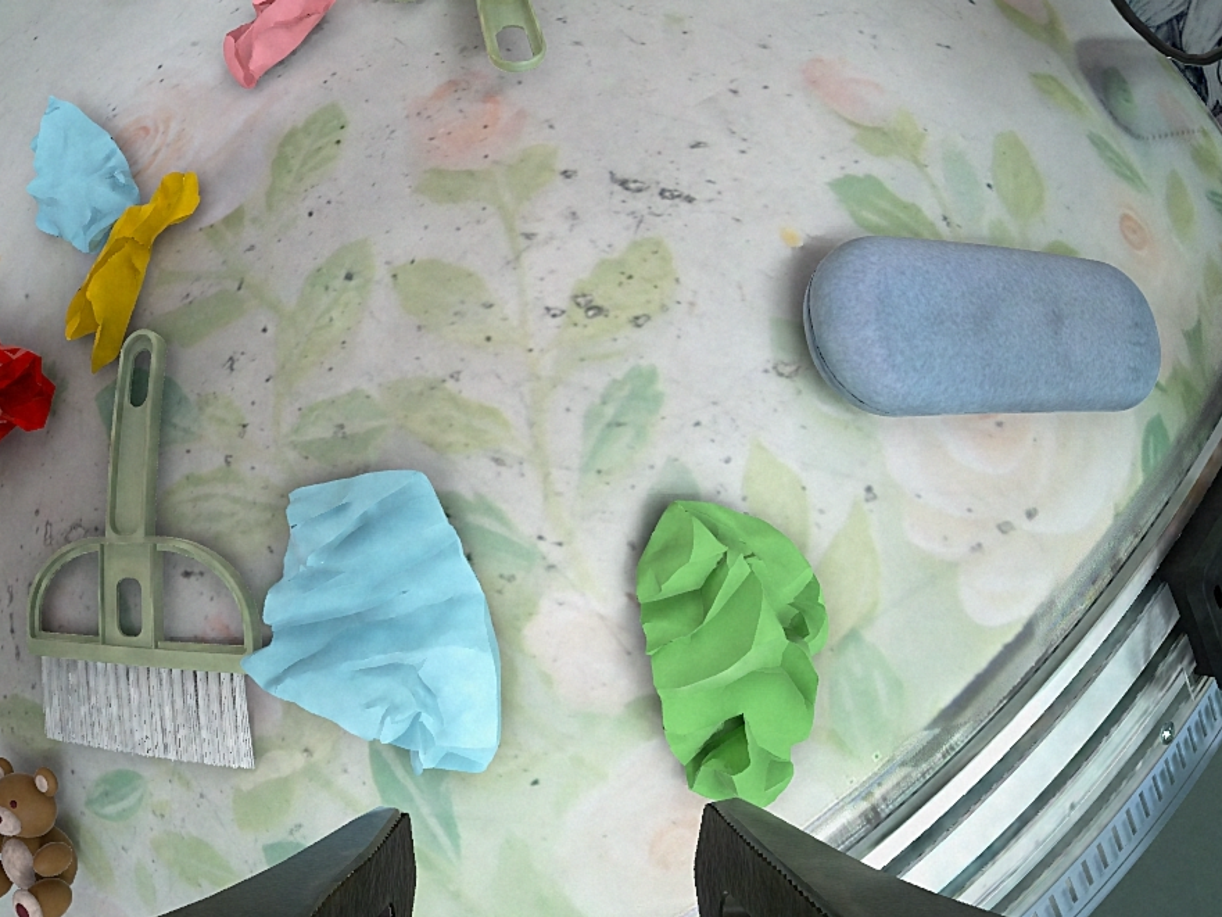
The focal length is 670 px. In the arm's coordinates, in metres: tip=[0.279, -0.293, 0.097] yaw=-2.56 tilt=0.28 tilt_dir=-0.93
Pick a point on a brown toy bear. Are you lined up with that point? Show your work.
Brown toy bear: pixel (32, 824)
Spot straight below the gripper: (557, 684)
Offset right in the picture ≈ -0.193 m
Offset up in the picture ≈ -0.063 m
Picture right, in the arm's axes = (cos(yaw), sin(yaw)) = (cos(-2.56), sin(-2.56)) = (-0.836, -0.549)
Picture up, in the arm's axes = (-sin(yaw), cos(yaw)) = (0.549, -0.836)
Move = offset right × picture right + offset up × picture up = -0.193 × (-0.836, -0.549) + (-0.063) × (0.549, -0.836) = (0.127, 0.159) m
Goal = tip + move = (0.279, -0.293) + (0.127, 0.159) = (0.406, -0.134) m
Distance to move = √(0.127² + 0.159²) = 0.203 m
Lined up (within 0.02 m)? 0.203 ≥ 0.02, so no
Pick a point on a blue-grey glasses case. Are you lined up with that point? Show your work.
Blue-grey glasses case: pixel (1075, 326)
Spot straight below the gripper: (557, 684)
Offset right in the picture ≈ 0.181 m
Offset up in the picture ≈ 0.118 m
Picture right, in the arm's axes = (cos(yaw), sin(yaw)) = (cos(-2.56), sin(-2.56)) = (-0.836, -0.549)
Picture up, in the arm's axes = (-sin(yaw), cos(yaw)) = (0.549, -0.836)
Move = offset right × picture right + offset up × picture up = 0.181 × (-0.836, -0.549) + 0.118 × (0.549, -0.836) = (-0.087, -0.198) m
Goal = tip + move = (0.279, -0.293) + (-0.087, -0.198) = (0.192, -0.491) m
Distance to move = √((-0.087)² + (-0.198)²) = 0.216 m
Lined up (within 0.02 m)? 0.216 ≥ 0.02, so no
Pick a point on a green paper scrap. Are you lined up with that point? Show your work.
Green paper scrap: pixel (756, 697)
Spot straight below the gripper: (557, 684)
Offset right in the picture ≈ 0.063 m
Offset up in the picture ≈ -0.004 m
Picture right, in the arm's axes = (cos(yaw), sin(yaw)) = (cos(-2.56), sin(-2.56)) = (-0.836, -0.549)
Picture up, in the arm's axes = (-sin(yaw), cos(yaw)) = (0.549, -0.836)
Move = offset right × picture right + offset up × picture up = 0.063 × (-0.836, -0.549) + (-0.004) × (0.549, -0.836) = (-0.055, -0.031) m
Goal = tip + move = (0.279, -0.293) + (-0.055, -0.031) = (0.224, -0.324) m
Distance to move = √((-0.055)² + (-0.031)²) = 0.063 m
Lined up (within 0.02 m)? 0.063 ≥ 0.02, so no
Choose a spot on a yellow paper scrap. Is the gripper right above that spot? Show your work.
Yellow paper scrap: pixel (118, 264)
Spot straight below the gripper: (557, 684)
Offset right in the picture ≈ -0.167 m
Offset up in the picture ≈ 0.150 m
Picture right, in the arm's axes = (cos(yaw), sin(yaw)) = (cos(-2.56), sin(-2.56)) = (-0.836, -0.549)
Picture up, in the arm's axes = (-sin(yaw), cos(yaw)) = (0.549, -0.836)
Move = offset right × picture right + offset up × picture up = -0.167 × (-0.836, -0.549) + 0.150 × (0.549, -0.836) = (0.222, -0.034) m
Goal = tip + move = (0.279, -0.293) + (0.222, -0.034) = (0.501, -0.327) m
Distance to move = √(0.222² + (-0.034)²) = 0.225 m
Lined up (within 0.02 m)? 0.225 ≥ 0.02, so no
